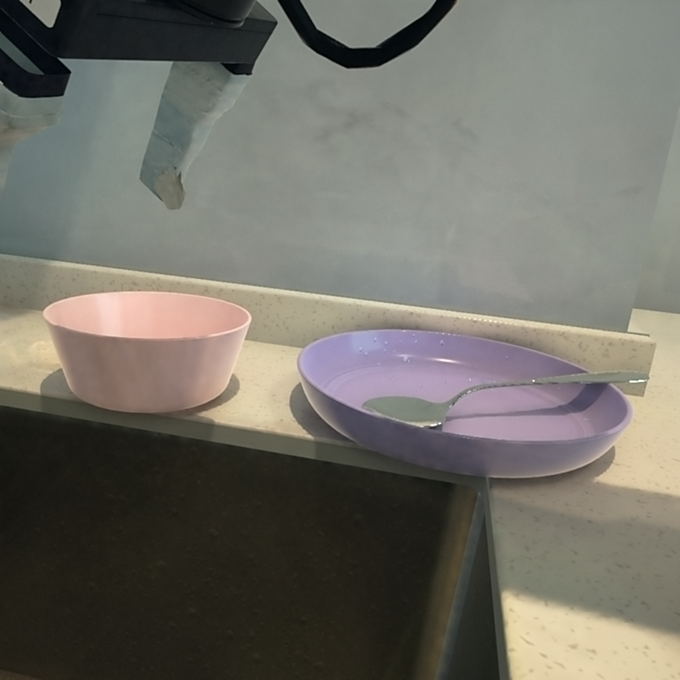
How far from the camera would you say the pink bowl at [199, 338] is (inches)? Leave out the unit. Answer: 12.3
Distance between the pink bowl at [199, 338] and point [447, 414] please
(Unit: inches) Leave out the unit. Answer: 6.2
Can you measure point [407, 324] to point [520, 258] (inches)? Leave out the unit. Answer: 4.0
